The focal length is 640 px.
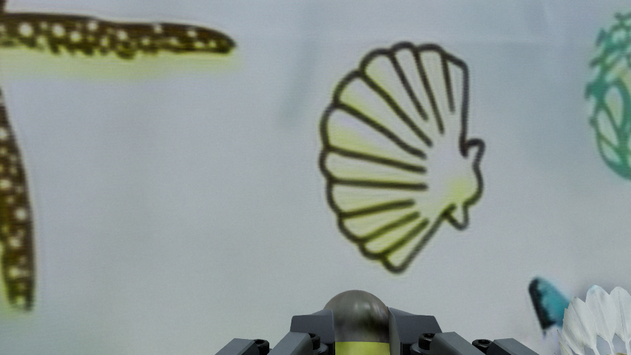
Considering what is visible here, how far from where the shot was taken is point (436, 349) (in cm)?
15.0

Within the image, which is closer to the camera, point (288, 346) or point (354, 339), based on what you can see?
point (288, 346)

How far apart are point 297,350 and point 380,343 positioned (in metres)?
0.074

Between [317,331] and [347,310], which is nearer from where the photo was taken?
[317,331]

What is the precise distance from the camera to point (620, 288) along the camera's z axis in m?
0.341

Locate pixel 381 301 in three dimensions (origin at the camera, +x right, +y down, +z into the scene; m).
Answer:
(0.023, 0.043, 0.221)

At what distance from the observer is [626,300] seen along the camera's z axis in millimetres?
335

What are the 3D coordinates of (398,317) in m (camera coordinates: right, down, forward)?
(0.025, 0.042, 0.193)

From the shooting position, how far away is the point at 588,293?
1.129 feet

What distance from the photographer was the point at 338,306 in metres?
0.216

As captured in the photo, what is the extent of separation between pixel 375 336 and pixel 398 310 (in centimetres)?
1.2

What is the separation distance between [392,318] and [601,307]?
0.186 m

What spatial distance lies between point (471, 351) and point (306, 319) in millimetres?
64

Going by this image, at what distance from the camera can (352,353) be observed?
0.207 metres

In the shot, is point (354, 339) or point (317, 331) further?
point (354, 339)

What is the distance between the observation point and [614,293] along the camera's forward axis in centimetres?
34.0

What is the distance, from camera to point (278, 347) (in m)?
0.143
